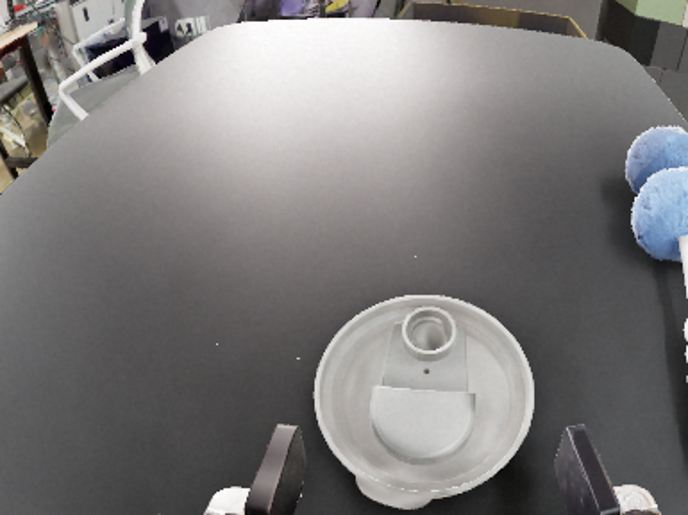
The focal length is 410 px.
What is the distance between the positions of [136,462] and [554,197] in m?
0.286

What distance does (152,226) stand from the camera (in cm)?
26.8

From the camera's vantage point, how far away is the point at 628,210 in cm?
22.8

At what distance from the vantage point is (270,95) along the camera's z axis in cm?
38.9

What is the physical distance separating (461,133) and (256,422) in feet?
0.846

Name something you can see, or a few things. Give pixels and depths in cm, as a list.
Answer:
- flask lid [422,379]: 16.4 cm
- stick [676,213]: 16.3 cm

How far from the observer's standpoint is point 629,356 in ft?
0.531

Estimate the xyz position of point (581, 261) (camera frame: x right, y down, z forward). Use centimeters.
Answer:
(13.4, 0.5, 20.6)

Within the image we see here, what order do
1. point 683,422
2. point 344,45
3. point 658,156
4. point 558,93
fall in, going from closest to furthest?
point 683,422, point 658,156, point 558,93, point 344,45

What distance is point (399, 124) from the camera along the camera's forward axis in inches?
12.79

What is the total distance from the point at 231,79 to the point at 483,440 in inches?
17.31

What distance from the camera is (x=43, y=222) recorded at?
288 mm

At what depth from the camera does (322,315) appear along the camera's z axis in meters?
0.206

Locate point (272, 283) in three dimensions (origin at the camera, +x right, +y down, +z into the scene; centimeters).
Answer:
(-3.9, 1.5, 22.4)

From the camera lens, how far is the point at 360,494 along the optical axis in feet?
0.476

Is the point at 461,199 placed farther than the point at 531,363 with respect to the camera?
Yes

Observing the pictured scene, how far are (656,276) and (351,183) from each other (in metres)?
0.206

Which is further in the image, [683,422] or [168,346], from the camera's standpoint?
[168,346]
